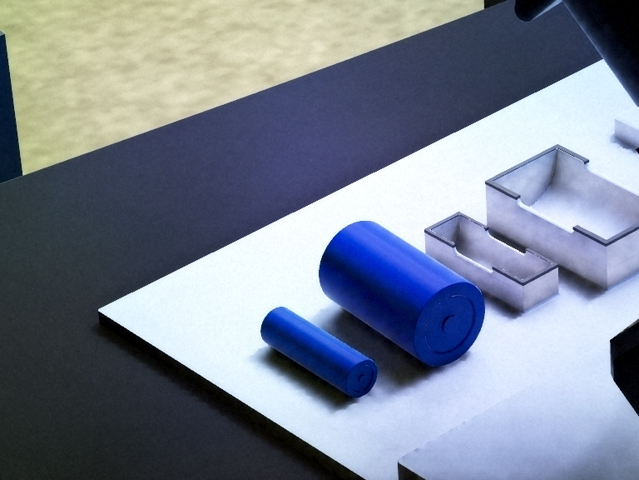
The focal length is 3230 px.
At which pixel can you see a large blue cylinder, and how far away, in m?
(384,281), 1.161 m

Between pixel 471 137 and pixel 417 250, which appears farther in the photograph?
pixel 471 137

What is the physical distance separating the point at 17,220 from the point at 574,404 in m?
0.274

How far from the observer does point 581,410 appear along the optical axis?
1.112 m

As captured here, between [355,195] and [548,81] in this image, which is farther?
[548,81]

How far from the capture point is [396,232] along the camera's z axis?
124.4 cm

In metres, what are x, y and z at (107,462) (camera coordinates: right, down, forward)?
(-0.075, 0.078, 1.137)

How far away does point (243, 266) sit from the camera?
1.230 m

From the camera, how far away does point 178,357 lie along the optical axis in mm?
1180

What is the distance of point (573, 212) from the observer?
4.080 feet

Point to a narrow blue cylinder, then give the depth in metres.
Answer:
(354,369), 1.142 metres

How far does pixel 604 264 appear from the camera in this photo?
119.5 centimetres

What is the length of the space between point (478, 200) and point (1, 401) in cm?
21.1

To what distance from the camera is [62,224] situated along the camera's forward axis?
4.188 feet

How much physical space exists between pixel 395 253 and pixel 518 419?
9.2cm

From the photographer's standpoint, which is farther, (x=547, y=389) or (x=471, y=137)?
(x=471, y=137)

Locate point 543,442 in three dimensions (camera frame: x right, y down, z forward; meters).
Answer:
(0.076, 0.069, 1.097)

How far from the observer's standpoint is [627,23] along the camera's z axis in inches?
41.20

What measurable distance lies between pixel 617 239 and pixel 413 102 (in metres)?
0.175
